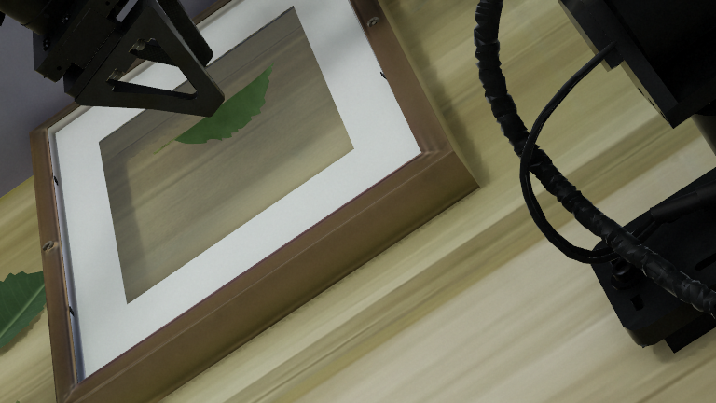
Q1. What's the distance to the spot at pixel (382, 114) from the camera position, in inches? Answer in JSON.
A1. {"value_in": 41.9}

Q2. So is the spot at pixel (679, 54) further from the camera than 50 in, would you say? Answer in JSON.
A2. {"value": false}

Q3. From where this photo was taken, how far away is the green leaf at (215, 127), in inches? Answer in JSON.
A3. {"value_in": 45.5}

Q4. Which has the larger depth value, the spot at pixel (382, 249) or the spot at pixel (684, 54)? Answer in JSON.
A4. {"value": "spot at pixel (382, 249)"}

